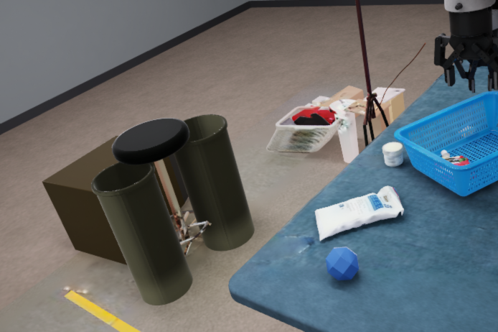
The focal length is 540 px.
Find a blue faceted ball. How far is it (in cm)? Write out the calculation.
Position in the image: (346, 266)
Opposite edges: (342, 247), (342, 280)
Span in pixels = 280 - 247 = 33 px
Physical span ~ 6.5 cm
Depth = focal length * physical span / span in pixels = 540 * 6.5 / 33 = 106.4 cm
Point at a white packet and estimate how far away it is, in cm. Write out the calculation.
Position in the image: (390, 208)
Opposite edges: (317, 224), (399, 199)
Span in pixels = sqrt((399 - 317)**2 + (224 - 199)**2) = 86 px
Physical span ~ 20.1 cm
Depth = focal length * physical span / span in pixels = 540 * 20.1 / 86 = 126.2 cm
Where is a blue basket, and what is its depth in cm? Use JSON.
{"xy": [486, 164], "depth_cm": 122.2}
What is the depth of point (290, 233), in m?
1.278
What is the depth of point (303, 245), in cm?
122.9
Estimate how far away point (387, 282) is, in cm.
107.3
